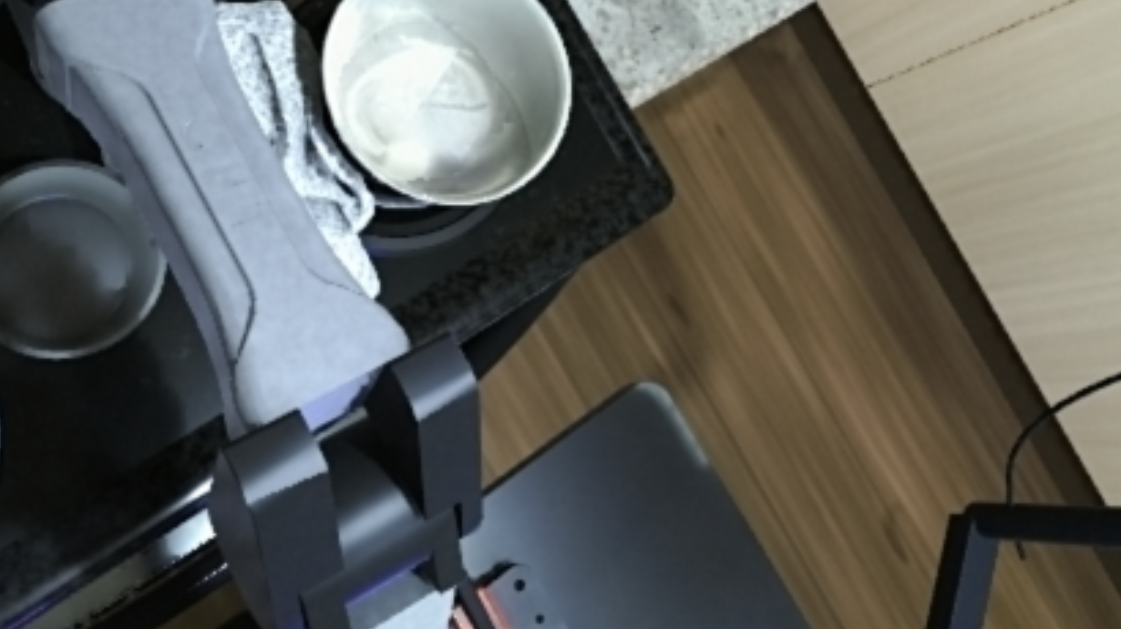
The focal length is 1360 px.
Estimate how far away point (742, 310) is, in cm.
200.7
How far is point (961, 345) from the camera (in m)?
2.153
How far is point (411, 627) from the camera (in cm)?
55.4
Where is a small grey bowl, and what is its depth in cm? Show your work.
Position in the image: (56, 293)
Edges: (8, 174), (99, 349)
Size in pixels = √((99 − 8)² + (349 − 174)²) = 197 px
True size ≈ 10.9 cm
Depth = focal length × true size ÷ size in pixels = 1360 × 10.9 ÷ 197 = 75.2 cm
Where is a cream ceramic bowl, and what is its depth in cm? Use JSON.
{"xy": [411, 102], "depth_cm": 87.7}
